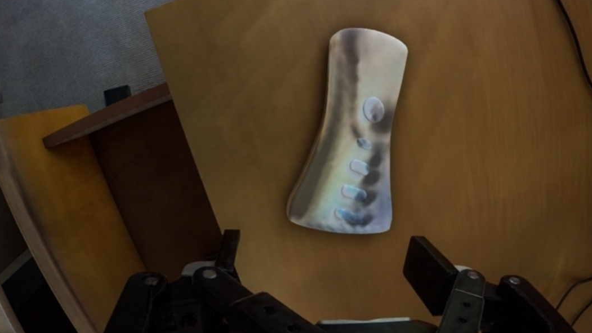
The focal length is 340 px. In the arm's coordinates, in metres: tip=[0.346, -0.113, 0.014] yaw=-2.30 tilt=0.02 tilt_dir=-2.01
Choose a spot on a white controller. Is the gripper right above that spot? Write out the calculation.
White controller: at (333, 176)
Going straight down, the gripper lands at: (313, 219)
Offset right in the image ~ 0.009 m
Offset up in the image ~ 0.026 m
Image right, in the arm's axes = (cos(yaw), sin(yaw)) = (cos(-2.30), sin(-2.30)) = (-0.666, -0.746)
Image up, in the arm's axes = (-sin(yaw), cos(yaw)) = (0.746, -0.666)
Move = offset right * image right + offset up * image up = 0.009 * (-0.666, -0.746) + 0.026 * (0.746, -0.666) = (0.013, -0.024) m
Target = tip + move = (0.346, -0.113) + (0.013, -0.024) = (0.359, -0.137) m
Distance to move = sqrt(0.013**2 + (-0.024)**2) = 0.027 m
Lined up (within 0.02 m)? 0.027 >= 0.02, so no
